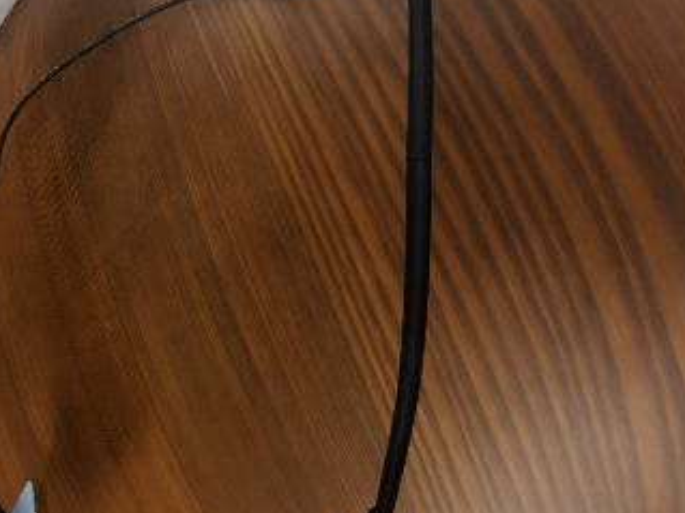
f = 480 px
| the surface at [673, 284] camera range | 143 millimetres. |
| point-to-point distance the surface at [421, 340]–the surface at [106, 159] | 246 millimetres. |
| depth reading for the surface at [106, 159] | 255 millimetres. |
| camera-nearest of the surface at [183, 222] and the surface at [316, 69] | The surface at [316, 69]. |
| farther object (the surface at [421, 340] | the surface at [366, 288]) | The surface at [366, 288]. |
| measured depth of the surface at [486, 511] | 169 millimetres. |
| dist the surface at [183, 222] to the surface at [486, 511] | 191 millimetres. |
